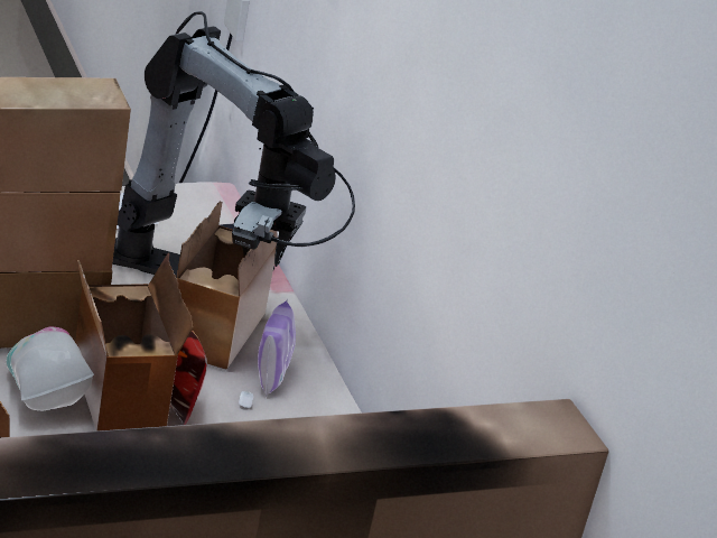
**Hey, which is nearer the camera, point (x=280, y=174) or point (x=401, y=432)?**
point (x=401, y=432)

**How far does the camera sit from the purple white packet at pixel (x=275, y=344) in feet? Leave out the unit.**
9.4

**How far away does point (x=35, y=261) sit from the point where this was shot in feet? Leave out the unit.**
9.3

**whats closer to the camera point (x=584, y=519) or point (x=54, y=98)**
point (x=584, y=519)

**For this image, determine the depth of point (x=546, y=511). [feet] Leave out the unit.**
7.2

